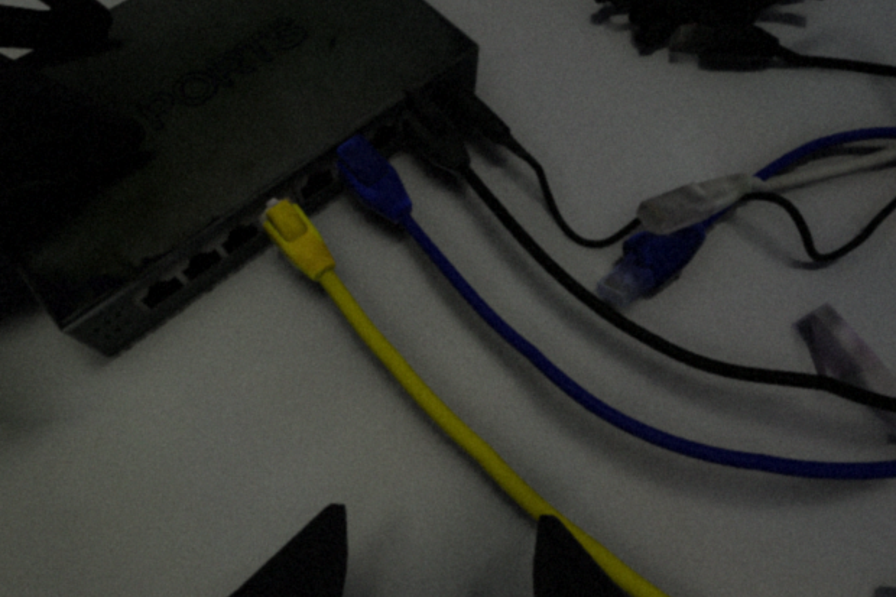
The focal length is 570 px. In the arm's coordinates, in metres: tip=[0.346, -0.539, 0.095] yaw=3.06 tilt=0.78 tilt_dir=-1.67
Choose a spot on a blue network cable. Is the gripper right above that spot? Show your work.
Blue network cable: pixel (862, 470)
Where the gripper would land: (438, 536)
Offset right in the picture ≈ 0.101 m
Offset up in the picture ≈ 0.019 m
Picture right, in the arm's axes = (cos(yaw), sin(yaw)) = (cos(3.06), sin(3.06)) = (-0.997, 0.082)
Picture up, in the arm's axes = (-sin(yaw), cos(yaw)) = (-0.082, -0.997)
Move = offset right · picture right + offset up · picture up = 0.101 · (-0.997, 0.082) + 0.019 · (-0.082, -0.997) = (-0.102, -0.011) m
New position = tip + move = (0.346, -0.539) + (-0.102, -0.011) = (0.244, -0.550) m
Length of the move = √((-0.102)² + (-0.011)²) = 0.103 m
Lined up (within 0.02 m)? 0.103 ≥ 0.02, so no
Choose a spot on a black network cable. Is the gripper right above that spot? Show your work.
Black network cable: pixel (817, 382)
Where the gripper would land: (438, 536)
Offset right in the picture ≈ 0.096 m
Offset up in the picture ≈ 0.041 m
Picture right, in the arm's axes = (cos(yaw), sin(yaw)) = (cos(3.06), sin(3.06)) = (-0.997, 0.082)
Picture up, in the arm's axes = (-sin(yaw), cos(yaw)) = (-0.082, -0.997)
Move = offset right · picture right + offset up · picture up = 0.096 · (-0.997, 0.082) + 0.041 · (-0.082, -0.997) = (-0.099, -0.033) m
New position = tip + move = (0.346, -0.539) + (-0.099, -0.033) = (0.247, -0.572) m
Length of the move = √((-0.099)² + (-0.033)²) = 0.104 m
Lined up (within 0.02 m)? 0.104 ≥ 0.02, so no
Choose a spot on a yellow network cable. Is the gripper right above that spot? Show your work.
Yellow network cable: pixel (421, 396)
Where the gripper would land: (438, 536)
Offset right in the picture ≈ -0.006 m
Offset up in the picture ≈ 0.036 m
Picture right, in the arm's axes = (cos(yaw), sin(yaw)) = (cos(3.06), sin(3.06)) = (-0.997, 0.082)
Picture up, in the arm's axes = (-sin(yaw), cos(yaw)) = (-0.082, -0.997)
Move = offset right · picture right + offset up · picture up = -0.006 · (-0.997, 0.082) + 0.036 · (-0.082, -0.997) = (0.003, -0.036) m
New position = tip + move = (0.346, -0.539) + (0.003, -0.036) = (0.349, -0.575) m
Length of the move = √(0.003² + (-0.036)²) = 0.036 m
Lined up (within 0.02 m)? 0.036 ≥ 0.02, so no
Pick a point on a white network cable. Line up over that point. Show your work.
White network cable: pixel (843, 169)
Where the gripper would land: (438, 536)
Offset right in the picture ≈ 0.139 m
Offset up in the picture ≈ 0.128 m
Picture right, in the arm's axes = (cos(yaw), sin(yaw)) = (cos(3.06), sin(3.06)) = (-0.997, 0.082)
Picture up, in the arm's axes = (-sin(yaw), cos(yaw)) = (-0.082, -0.997)
Move = offset right · picture right + offset up · picture up = 0.139 · (-0.997, 0.082) + 0.128 · (-0.082, -0.997) = (-0.149, -0.116) m
New position = tip + move = (0.346, -0.539) + (-0.149, -0.116) = (0.197, -0.655) m
Length of the move = √((-0.149)² + (-0.116)²) = 0.189 m
Lined up to begin with (within 0.02 m)? 0.189 ≥ 0.02, so no
